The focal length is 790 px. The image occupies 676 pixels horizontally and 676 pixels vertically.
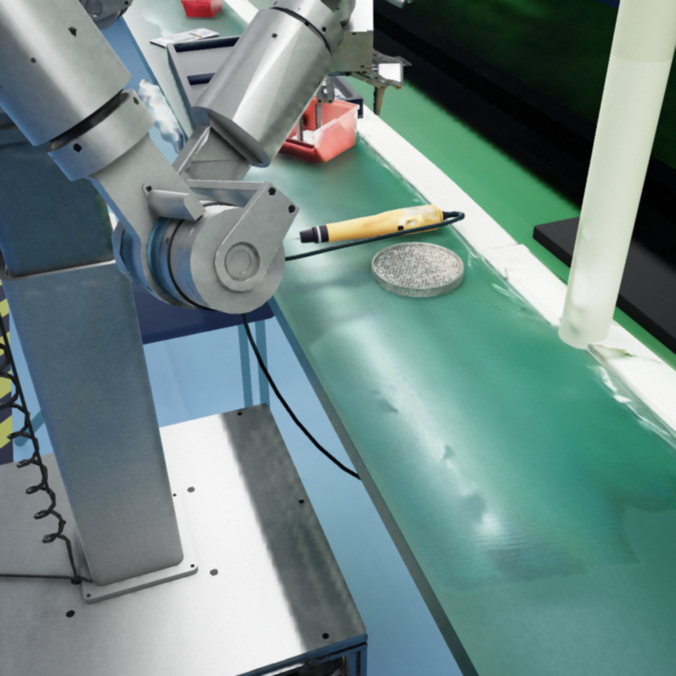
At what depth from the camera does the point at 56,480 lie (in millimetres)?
1405

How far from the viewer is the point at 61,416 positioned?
1.008 m

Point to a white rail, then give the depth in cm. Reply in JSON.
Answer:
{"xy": [380, 135], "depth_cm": 145.2}

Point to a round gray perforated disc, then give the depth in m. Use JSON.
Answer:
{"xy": [453, 267], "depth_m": 1.057}

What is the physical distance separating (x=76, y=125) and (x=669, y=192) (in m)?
1.048

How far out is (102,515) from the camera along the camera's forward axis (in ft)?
3.693

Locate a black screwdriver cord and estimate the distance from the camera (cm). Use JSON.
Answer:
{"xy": [456, 214], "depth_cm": 113.9}

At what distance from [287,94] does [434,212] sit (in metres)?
0.578

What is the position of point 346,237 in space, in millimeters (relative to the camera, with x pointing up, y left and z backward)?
(144, -13, -1124)

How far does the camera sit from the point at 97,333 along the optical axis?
960 millimetres

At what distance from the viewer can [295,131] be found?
4.760 feet

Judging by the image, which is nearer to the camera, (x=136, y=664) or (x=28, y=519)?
(x=136, y=664)

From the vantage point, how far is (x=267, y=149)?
1.921 ft

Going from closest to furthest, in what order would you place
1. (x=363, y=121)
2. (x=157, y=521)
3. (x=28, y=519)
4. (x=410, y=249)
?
1. (x=410, y=249)
2. (x=157, y=521)
3. (x=28, y=519)
4. (x=363, y=121)

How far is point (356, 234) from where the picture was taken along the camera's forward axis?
3.685ft

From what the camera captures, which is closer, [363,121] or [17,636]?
[17,636]

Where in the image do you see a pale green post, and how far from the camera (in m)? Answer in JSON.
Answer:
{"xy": [614, 168], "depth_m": 0.791}

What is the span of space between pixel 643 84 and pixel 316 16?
1.106 feet

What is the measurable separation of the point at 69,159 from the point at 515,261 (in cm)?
72.2

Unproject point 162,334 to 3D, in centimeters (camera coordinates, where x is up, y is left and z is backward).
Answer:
(0.7, 34.2, -153.4)

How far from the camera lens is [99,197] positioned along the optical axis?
87.8 cm
